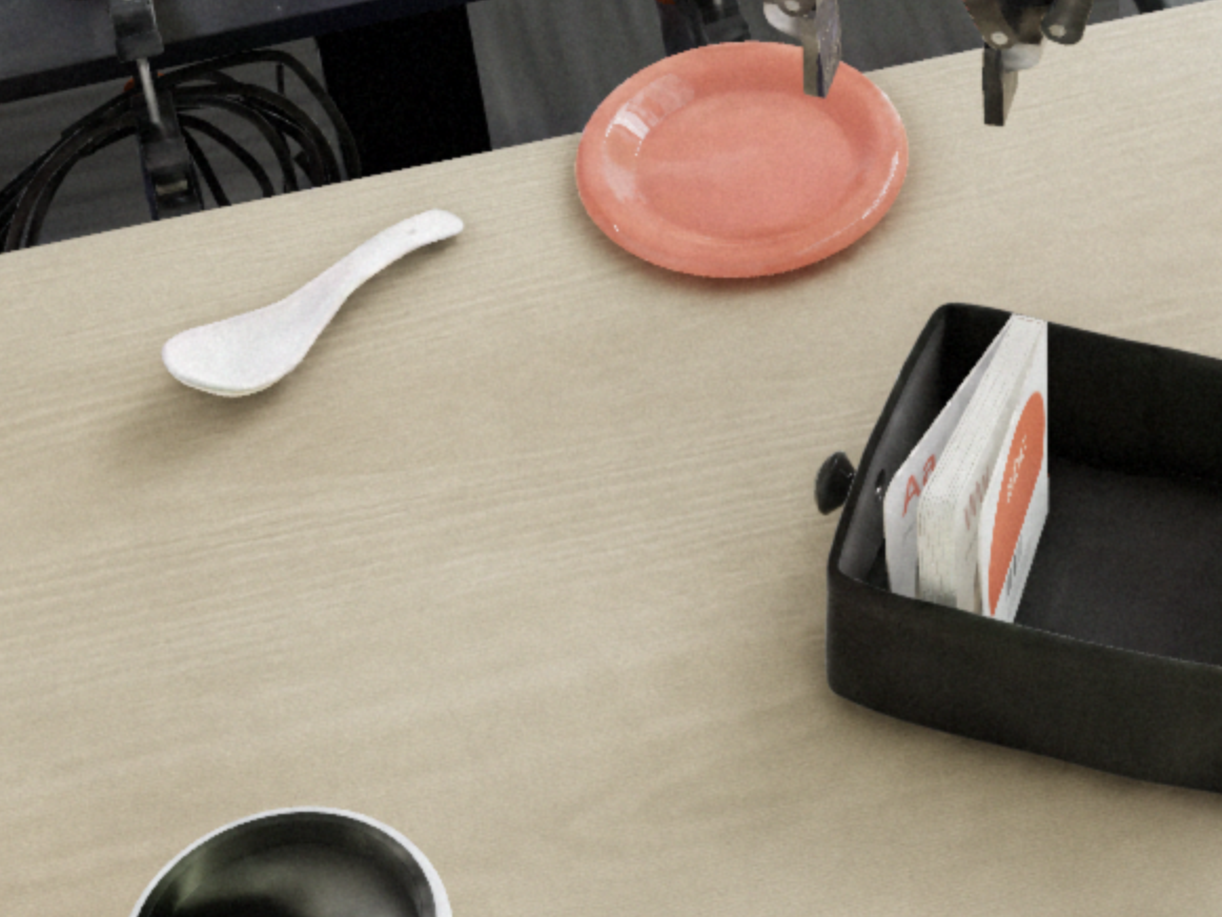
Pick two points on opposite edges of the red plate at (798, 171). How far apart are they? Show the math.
Real span ≈ 13.5 cm
Opposite edges: (576, 159), (908, 159)
Span in the image = 908 − 576 = 332 px
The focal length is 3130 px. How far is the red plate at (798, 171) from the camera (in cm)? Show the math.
Distance = focal length × real span ÷ span in the image = 3130 × 13.5 ÷ 332 = 127.3 cm
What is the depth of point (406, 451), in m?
1.177
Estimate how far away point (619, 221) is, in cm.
124.1
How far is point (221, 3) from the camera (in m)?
1.445
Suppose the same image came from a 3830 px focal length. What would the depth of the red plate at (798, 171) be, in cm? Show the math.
Distance = focal length × real span ÷ span in the image = 3830 × 13.5 ÷ 332 = 155.7 cm
